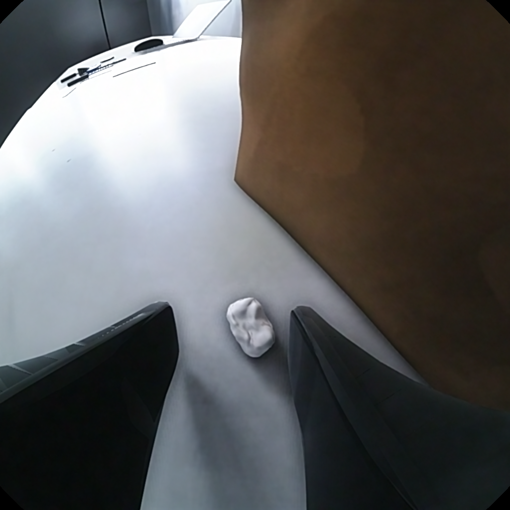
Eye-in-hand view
[INFO] fingertip distance (the point at x=226, y=134): 6 in.
[INFO] fingertip distance (the point at x=133, y=145): 7 in.
[INFO] distance from camera to the point at x=291, y=157: 3 in.
